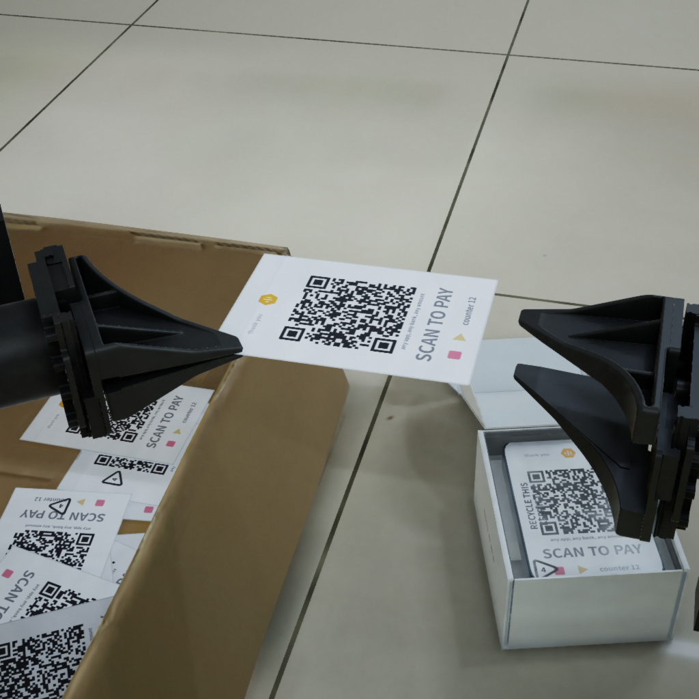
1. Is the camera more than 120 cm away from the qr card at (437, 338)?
nope
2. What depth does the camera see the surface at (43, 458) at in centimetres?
97.4
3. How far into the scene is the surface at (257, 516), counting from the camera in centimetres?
80.1
